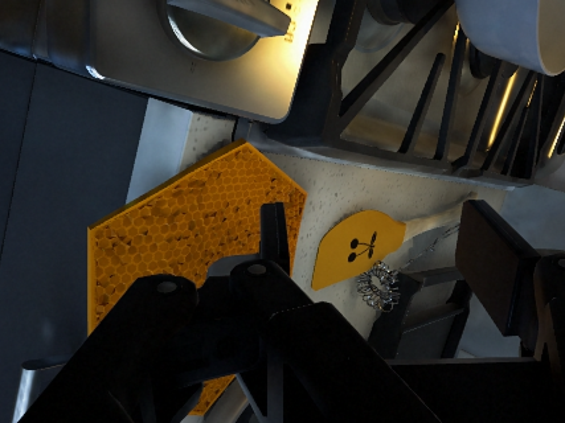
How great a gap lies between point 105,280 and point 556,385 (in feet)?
0.813

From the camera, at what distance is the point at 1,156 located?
0.460 metres

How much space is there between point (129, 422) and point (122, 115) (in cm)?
31.6

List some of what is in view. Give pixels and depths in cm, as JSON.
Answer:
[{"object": "yellow spatula", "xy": [351, 237], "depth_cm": 46.8}, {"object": "wire whisk", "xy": [367, 287], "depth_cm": 50.2}]

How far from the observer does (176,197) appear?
0.997 ft

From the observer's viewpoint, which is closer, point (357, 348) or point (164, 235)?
point (357, 348)

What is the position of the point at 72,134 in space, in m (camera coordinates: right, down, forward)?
(-0.151, -0.055, 0.403)

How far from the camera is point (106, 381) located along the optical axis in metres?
0.087

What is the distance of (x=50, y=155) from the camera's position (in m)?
0.419

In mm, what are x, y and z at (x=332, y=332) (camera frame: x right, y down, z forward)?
(8, 20, 92)

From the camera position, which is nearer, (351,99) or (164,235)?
(164,235)

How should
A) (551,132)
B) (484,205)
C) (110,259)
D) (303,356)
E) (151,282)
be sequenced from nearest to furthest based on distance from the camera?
1. (303,356)
2. (151,282)
3. (484,205)
4. (110,259)
5. (551,132)

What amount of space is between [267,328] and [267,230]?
4.5 cm

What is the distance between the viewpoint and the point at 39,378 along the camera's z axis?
369mm

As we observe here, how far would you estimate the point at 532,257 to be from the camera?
0.426 feet

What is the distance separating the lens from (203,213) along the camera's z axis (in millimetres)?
322

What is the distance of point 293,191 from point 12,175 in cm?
23.5

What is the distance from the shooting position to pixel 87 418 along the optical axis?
0.080 m
